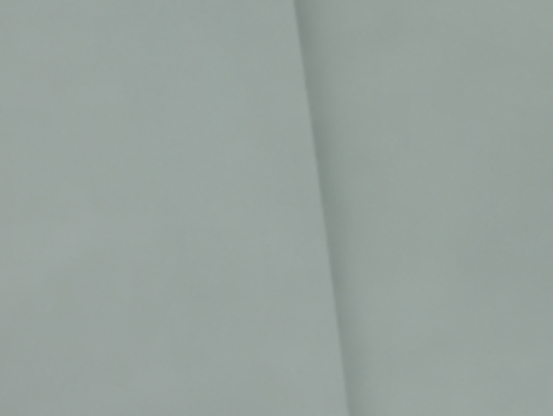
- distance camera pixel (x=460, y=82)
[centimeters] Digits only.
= 78.2
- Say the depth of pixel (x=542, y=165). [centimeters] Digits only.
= 79.9
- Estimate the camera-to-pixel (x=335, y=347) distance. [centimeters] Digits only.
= 72.6
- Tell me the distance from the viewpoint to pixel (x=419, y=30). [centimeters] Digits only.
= 77.5
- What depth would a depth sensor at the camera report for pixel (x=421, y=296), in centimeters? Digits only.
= 75.8
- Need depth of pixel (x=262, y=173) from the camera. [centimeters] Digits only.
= 72.1
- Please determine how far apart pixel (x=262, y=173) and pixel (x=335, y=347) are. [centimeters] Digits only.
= 4.5
